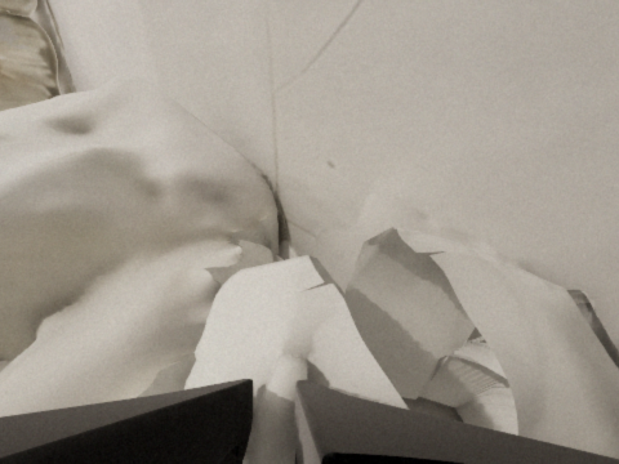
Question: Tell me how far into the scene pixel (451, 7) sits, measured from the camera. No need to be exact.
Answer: roughly 14 cm

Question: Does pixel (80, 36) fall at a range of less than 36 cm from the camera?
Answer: no

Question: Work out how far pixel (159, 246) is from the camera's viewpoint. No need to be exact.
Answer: roughly 23 cm

